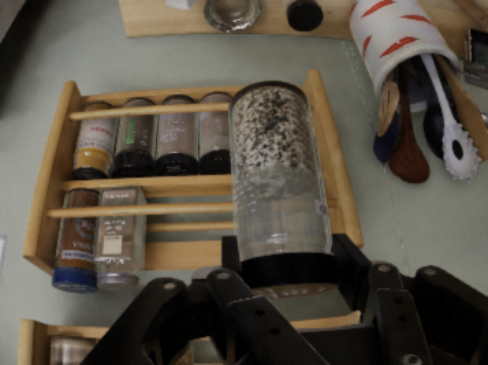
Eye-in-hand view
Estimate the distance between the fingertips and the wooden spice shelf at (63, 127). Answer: 313 millimetres
